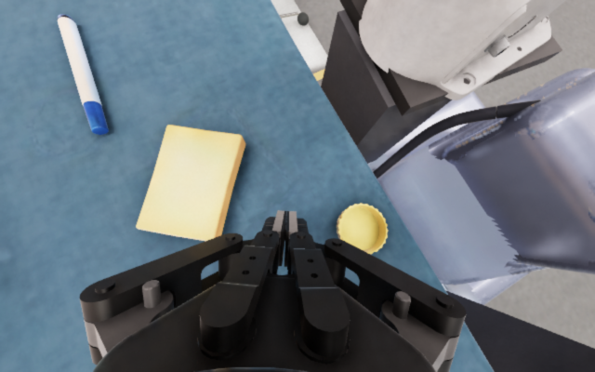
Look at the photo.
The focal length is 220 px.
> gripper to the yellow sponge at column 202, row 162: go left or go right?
left
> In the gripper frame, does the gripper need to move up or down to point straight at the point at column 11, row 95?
up
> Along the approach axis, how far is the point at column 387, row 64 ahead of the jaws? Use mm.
~115 millimetres
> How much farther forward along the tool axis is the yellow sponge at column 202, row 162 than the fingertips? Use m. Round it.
~0.05 metres
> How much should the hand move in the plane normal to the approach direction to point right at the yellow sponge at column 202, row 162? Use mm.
left by 77 millimetres, then up by 40 millimetres
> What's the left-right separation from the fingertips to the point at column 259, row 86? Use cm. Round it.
left by 3 centimetres
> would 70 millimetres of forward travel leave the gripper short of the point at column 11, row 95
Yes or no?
yes
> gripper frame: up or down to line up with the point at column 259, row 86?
up
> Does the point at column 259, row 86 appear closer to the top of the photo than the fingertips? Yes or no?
yes
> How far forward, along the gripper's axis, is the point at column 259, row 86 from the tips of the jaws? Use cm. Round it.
~12 centimetres
